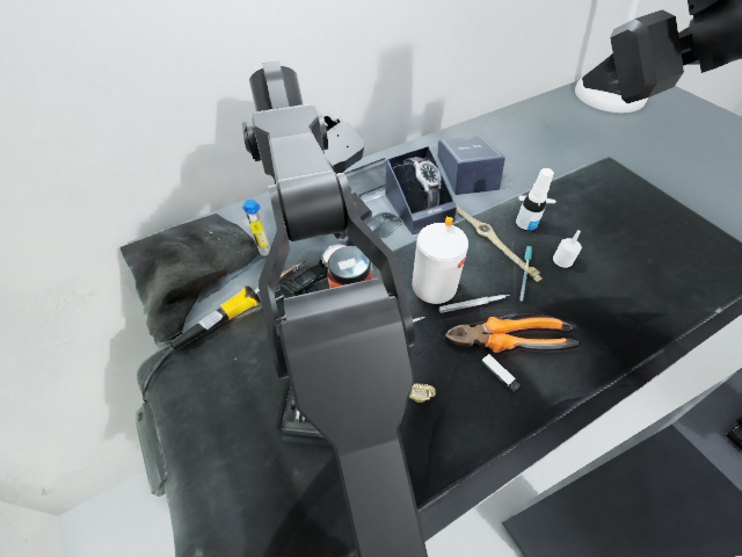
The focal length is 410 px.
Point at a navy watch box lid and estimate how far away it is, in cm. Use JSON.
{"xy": [470, 171], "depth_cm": 68.9}
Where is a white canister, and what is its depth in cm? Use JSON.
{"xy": [438, 283], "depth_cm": 53.2}
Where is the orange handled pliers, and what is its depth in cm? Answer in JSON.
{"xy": [482, 334], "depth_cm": 52.5}
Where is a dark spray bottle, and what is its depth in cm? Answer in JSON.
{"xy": [528, 208], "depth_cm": 62.3}
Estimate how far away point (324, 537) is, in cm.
40.0
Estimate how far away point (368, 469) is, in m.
0.229
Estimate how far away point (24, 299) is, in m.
0.639
